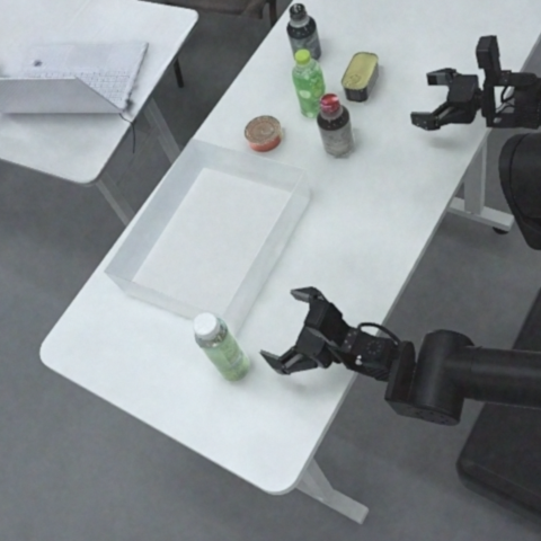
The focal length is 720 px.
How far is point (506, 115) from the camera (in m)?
1.34
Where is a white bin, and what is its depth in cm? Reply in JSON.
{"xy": [193, 251], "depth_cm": 140.9}
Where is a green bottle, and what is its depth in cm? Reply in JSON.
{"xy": [307, 87], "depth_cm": 143.4}
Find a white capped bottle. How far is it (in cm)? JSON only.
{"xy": [225, 362], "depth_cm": 117.7}
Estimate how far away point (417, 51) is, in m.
1.55
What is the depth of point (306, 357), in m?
1.13
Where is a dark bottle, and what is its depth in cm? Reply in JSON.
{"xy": [336, 138], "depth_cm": 139.4}
